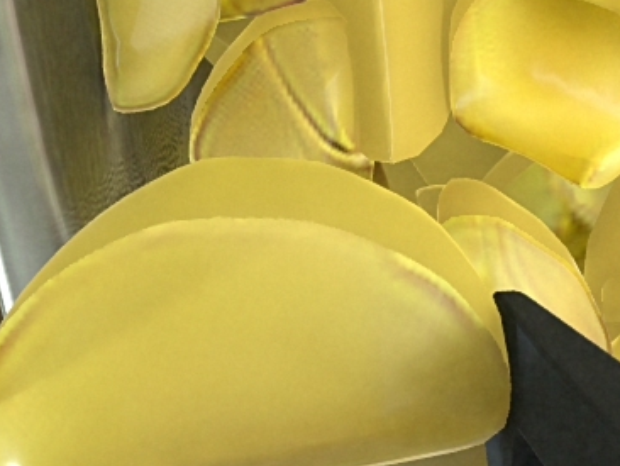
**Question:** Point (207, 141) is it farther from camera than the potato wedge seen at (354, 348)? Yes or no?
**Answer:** Yes

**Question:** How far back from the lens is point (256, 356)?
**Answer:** About 0.091 meters

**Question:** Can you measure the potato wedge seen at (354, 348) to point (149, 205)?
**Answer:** About 0.023 meters

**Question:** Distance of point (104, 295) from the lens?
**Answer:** About 0.091 meters

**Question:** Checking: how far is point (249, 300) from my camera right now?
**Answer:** About 0.091 meters

